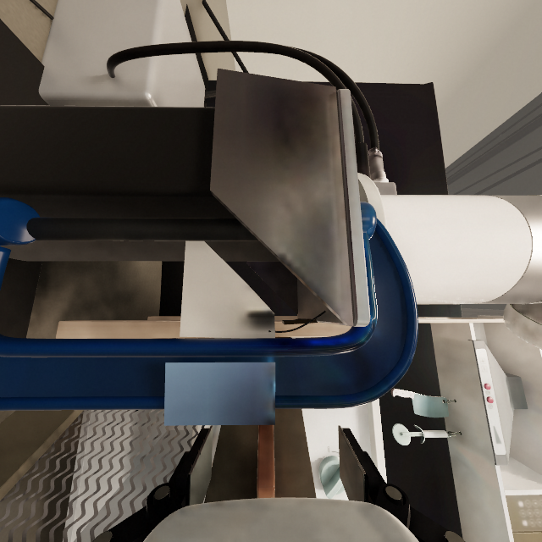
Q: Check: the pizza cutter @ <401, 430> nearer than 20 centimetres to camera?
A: no
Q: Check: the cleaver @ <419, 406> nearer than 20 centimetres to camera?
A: no
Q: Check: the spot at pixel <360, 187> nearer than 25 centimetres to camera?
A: yes
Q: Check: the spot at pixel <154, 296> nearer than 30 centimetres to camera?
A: no
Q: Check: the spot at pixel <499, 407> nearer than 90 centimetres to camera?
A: yes
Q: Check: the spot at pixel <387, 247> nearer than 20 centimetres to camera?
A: yes
